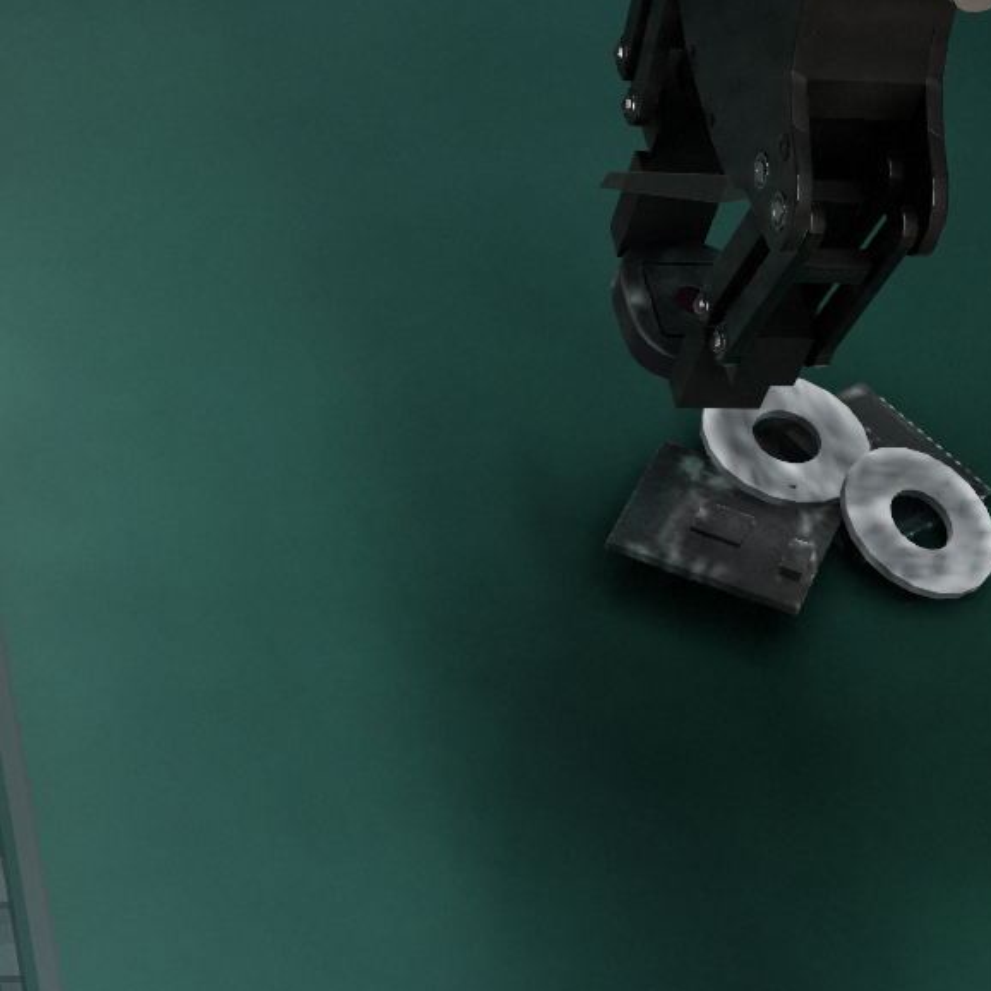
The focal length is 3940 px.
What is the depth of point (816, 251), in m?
0.611
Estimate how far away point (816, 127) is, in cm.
61.2
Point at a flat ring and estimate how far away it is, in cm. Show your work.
Position in the image: (882, 546)
Edge pixels: (854, 465), (983, 581)
Size in pixels = sqrt((983 - 854)^2 + (581 - 465)^2) = 173 px
Actual size: about 3.3 cm
Depth = focal length * actual size / size in pixels = 3940 * 3.3 / 173 = 75.2 cm
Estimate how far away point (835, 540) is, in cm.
76.0
